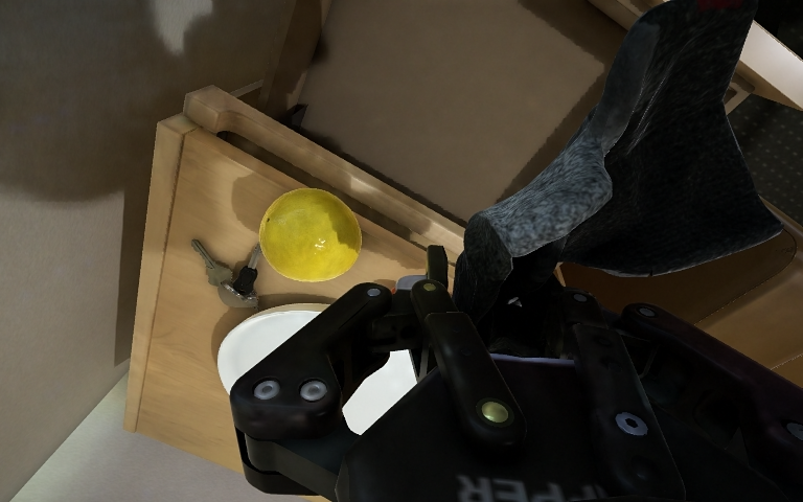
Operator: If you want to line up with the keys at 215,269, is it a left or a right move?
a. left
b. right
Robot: a. left
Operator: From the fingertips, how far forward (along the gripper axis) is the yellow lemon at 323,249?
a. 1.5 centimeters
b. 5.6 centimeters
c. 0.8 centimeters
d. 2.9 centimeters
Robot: b. 5.6 centimeters
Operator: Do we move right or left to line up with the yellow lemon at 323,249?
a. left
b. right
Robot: a. left
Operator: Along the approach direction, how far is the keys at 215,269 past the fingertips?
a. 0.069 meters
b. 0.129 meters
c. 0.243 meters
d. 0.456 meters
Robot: b. 0.129 meters
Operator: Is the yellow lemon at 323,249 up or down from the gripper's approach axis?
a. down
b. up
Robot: a. down
